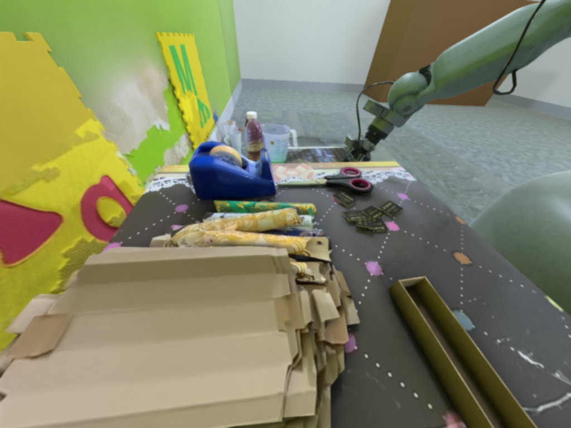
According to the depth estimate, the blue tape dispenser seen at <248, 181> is twenty centimetres from the camera.
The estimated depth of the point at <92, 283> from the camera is eleven centimetres.
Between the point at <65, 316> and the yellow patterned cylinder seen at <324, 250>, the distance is seventeen centimetres.
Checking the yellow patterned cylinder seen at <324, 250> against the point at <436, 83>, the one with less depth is the yellow patterned cylinder seen at <324, 250>.
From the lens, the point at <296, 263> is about fourteen centimetres away.
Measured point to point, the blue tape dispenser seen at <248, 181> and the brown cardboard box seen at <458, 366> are twenty-three centimetres apart.
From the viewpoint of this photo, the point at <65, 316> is ten centimetres away.
